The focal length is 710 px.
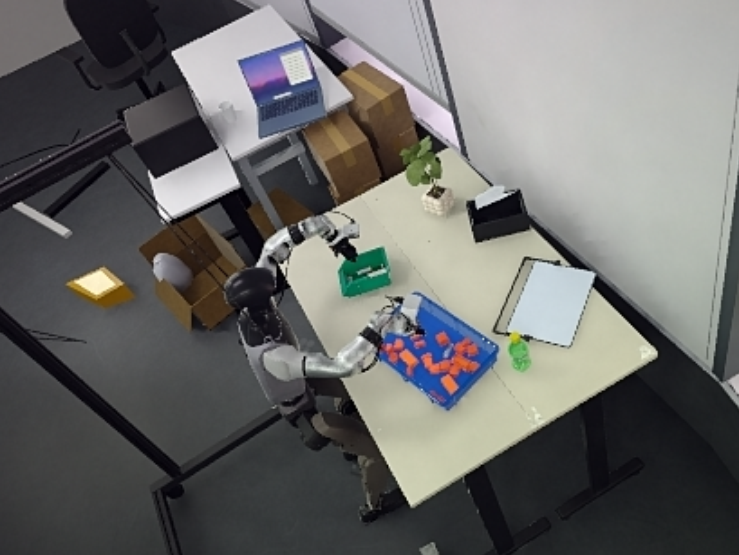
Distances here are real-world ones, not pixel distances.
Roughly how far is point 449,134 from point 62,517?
2410 millimetres

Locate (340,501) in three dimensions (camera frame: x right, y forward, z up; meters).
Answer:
(-0.111, 2.822, -0.880)

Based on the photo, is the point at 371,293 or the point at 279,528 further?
the point at 279,528

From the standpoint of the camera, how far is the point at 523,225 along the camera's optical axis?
2.37 metres

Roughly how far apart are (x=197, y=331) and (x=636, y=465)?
218.0 centimetres

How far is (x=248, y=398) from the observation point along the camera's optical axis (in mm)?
3276

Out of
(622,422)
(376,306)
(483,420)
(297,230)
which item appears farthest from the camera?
(622,422)

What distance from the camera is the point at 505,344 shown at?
2.13 metres

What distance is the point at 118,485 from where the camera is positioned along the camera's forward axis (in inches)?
125.44

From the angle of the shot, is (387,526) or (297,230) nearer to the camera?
(297,230)

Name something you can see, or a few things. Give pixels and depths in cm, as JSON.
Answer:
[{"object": "whiteboard", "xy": [566, 295], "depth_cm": 217.1}, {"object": "green bin", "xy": [346, 268], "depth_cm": 246.9}, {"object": "green plant", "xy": [432, 197], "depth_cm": 251.0}, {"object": "blue bin", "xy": [454, 328], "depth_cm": 221.0}, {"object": "black box", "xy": [485, 228], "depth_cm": 237.0}]

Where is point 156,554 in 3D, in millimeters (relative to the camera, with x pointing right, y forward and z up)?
(-846, 2921, -1101)

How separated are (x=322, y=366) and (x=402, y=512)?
3.512ft

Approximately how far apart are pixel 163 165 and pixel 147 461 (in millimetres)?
1313

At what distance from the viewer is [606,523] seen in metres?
2.46

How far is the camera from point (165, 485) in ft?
9.68

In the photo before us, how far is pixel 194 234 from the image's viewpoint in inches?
148.48

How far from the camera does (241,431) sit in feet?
9.86
